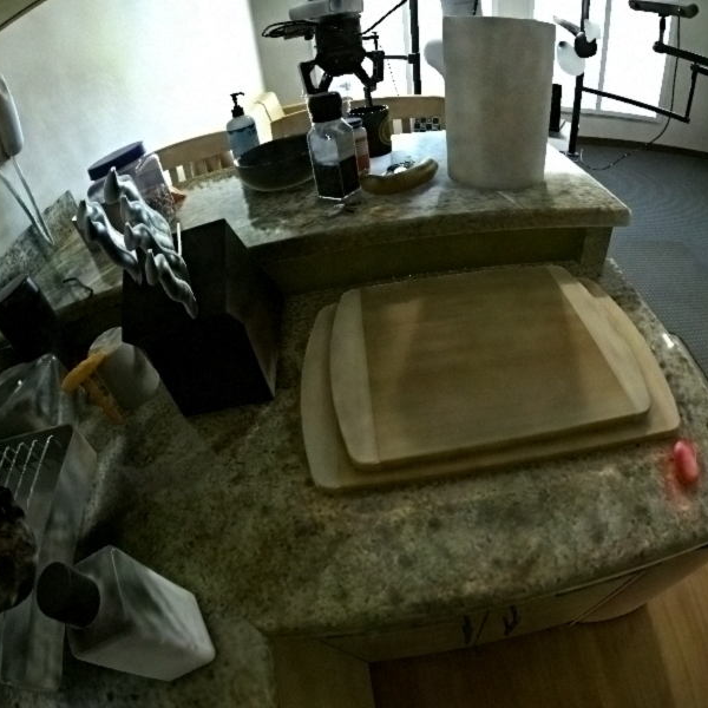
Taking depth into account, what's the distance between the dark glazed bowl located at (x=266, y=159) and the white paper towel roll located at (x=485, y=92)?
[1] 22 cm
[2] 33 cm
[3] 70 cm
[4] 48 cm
4

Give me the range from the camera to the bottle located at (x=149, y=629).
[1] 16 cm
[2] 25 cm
2

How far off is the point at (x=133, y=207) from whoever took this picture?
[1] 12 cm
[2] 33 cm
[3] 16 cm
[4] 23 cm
2

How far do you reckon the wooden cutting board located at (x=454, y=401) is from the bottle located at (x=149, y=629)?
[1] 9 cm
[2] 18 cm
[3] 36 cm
3

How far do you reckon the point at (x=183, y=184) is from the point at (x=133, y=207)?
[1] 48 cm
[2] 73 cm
2

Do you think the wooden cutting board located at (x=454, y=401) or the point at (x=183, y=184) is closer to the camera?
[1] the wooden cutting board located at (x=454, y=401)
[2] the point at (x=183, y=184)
1

